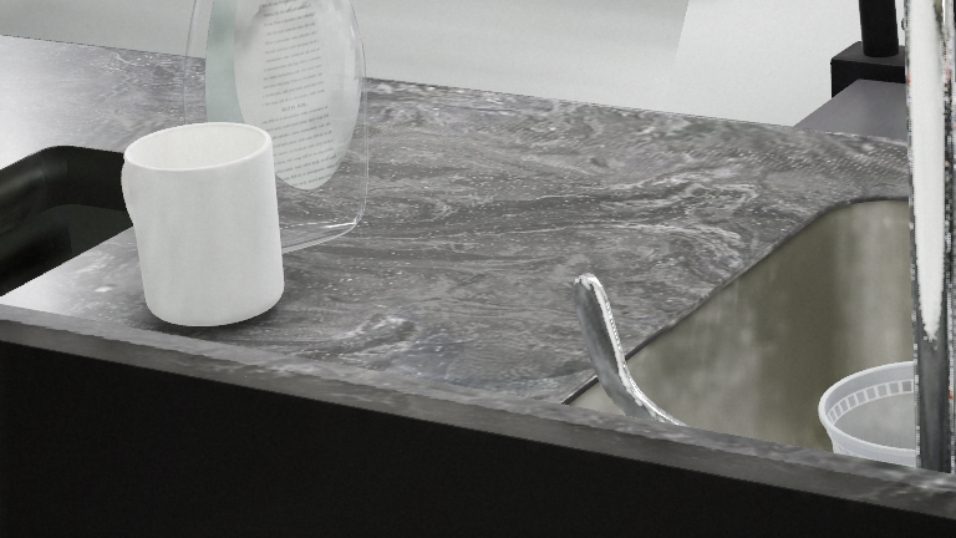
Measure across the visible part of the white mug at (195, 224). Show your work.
True span ~ 7.5 cm
Edge pixels: (135, 230), (278, 218)
Apparent span = sqrt((278 - 135)**2 + (230 - 218)**2) = 144 px
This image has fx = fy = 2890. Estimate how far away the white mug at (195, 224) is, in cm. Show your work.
Distance = focal length * true span / apparent span = 2890 * 7.5 / 144 = 150.5 cm
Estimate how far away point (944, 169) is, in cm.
107.2
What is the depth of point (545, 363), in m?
1.434
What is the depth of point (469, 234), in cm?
161.3
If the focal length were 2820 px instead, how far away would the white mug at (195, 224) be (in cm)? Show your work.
Distance = focal length * true span / apparent span = 2820 * 7.5 / 144 = 146.9 cm
